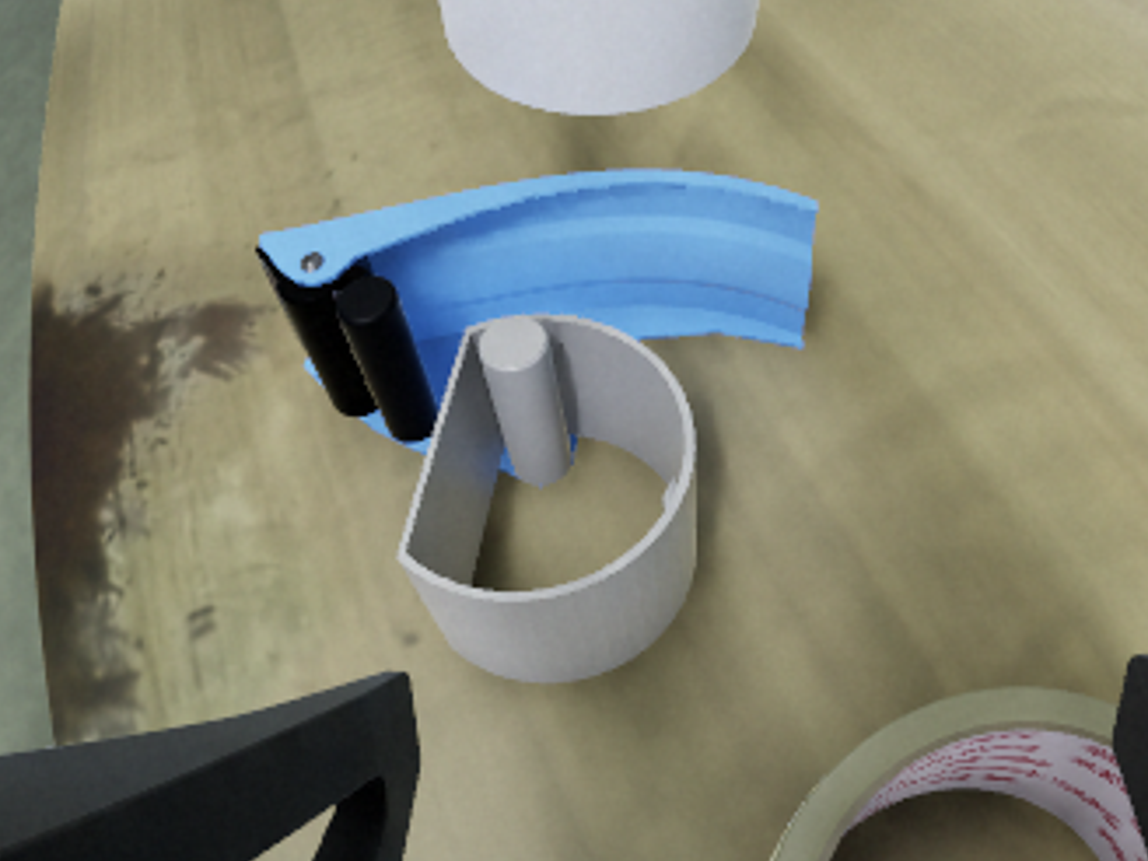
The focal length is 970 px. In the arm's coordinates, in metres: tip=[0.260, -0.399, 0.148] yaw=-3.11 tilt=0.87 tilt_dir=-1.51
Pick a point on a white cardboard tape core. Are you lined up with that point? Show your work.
White cardboard tape core: at (645, 22)
Where the gripper would land if lowered straight down: (745, 851)
Offset right in the image: about -0.020 m
Offset up in the image: about 0.140 m
Image right, in the arm's axes = (cos(yaw), sin(yaw)) = (cos(-3.11), sin(-3.11)) = (-1.000, -0.032)
Image up, in the arm's axes = (-sin(yaw), cos(yaw)) = (0.032, -1.000)
Move = offset right * image right + offset up * image up = -0.020 * (-1.000, -0.032) + 0.140 * (0.032, -1.000) = (0.024, -0.139) m
Goal = tip + move = (0.260, -0.399) + (0.024, -0.139) = (0.284, -0.538) m
Distance to move = sqrt(0.024^2 + (-0.139)^2) = 0.141 m
Lined up (within 0.02 m)? 0.141 >= 0.02, so no
